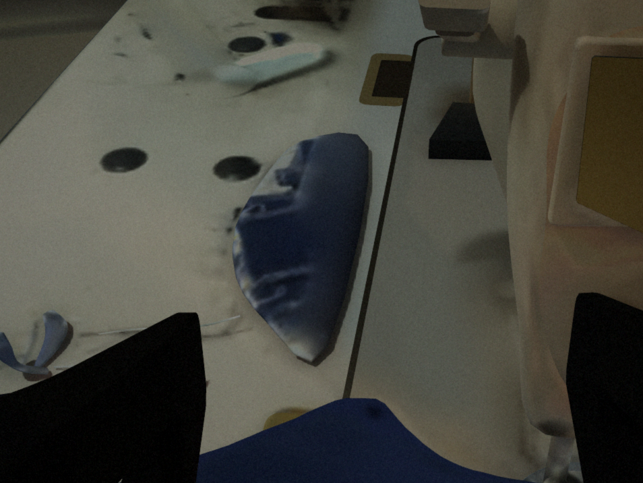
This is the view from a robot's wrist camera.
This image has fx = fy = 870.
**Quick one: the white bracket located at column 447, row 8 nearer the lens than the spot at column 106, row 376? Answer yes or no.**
no

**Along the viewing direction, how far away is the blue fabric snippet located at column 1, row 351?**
35.9 cm

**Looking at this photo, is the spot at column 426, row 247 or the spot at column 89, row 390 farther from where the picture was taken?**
the spot at column 426, row 247

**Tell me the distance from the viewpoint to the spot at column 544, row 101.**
17.6 cm

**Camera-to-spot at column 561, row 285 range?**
20.5 cm

